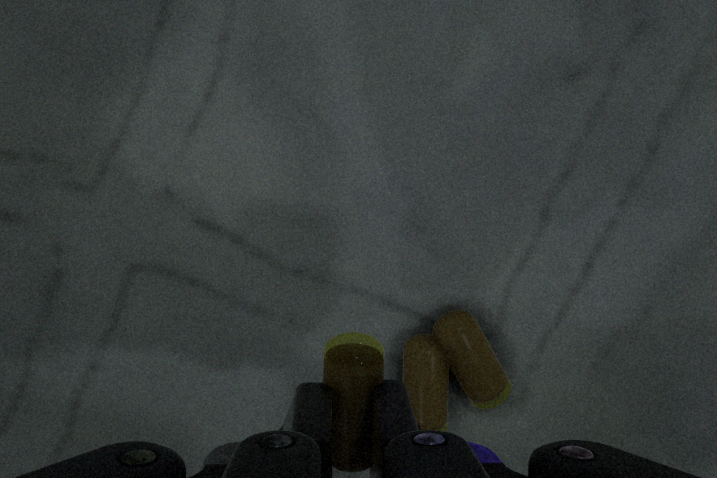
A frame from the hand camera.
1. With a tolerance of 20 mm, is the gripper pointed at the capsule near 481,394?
no
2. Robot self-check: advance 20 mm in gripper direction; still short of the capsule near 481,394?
yes
